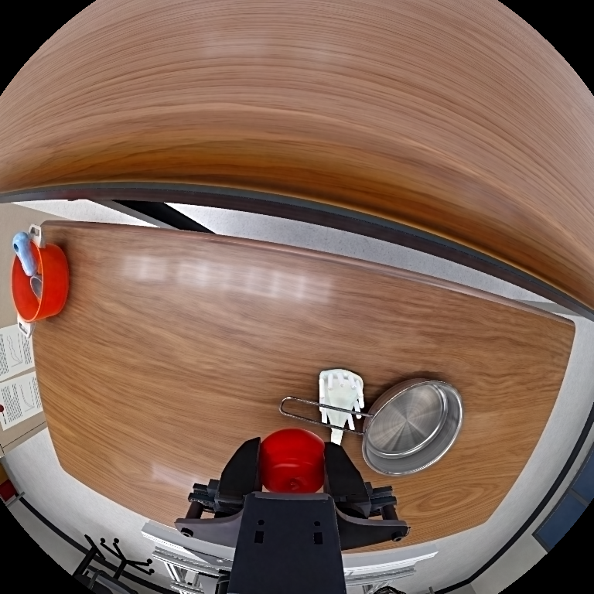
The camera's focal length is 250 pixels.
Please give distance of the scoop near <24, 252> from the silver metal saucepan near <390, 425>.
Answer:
15.3 in
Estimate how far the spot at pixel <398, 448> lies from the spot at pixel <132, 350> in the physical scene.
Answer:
10.5 in
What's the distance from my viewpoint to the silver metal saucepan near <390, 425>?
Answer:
7.5 in
